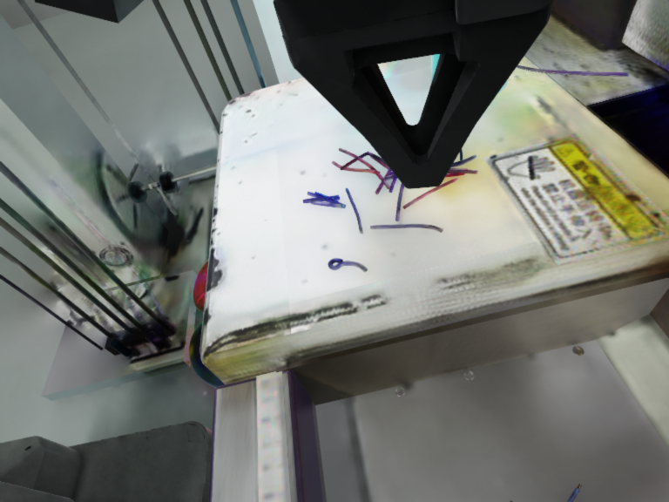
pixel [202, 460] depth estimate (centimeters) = 77.1
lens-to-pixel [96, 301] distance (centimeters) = 106.6
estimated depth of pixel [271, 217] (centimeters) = 24.4
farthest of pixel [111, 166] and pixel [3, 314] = pixel [3, 314]
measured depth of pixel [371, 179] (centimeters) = 24.7
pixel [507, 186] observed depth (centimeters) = 21.9
